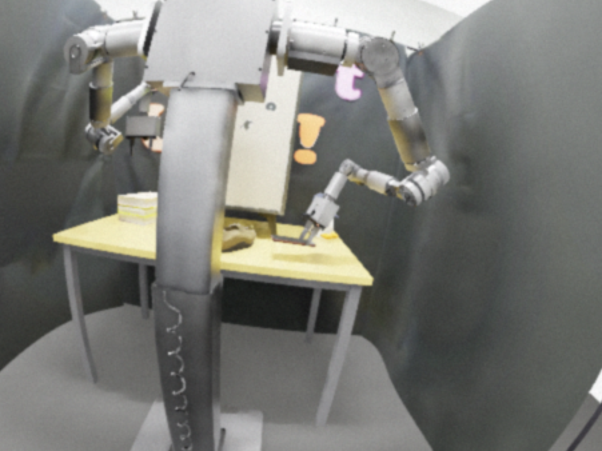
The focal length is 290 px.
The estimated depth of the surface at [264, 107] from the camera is 112.5 centimetres.
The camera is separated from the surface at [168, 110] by 56.1 centimetres.
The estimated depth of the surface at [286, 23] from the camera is 53.0 centimetres.
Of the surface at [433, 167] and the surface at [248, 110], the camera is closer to the surface at [433, 167].
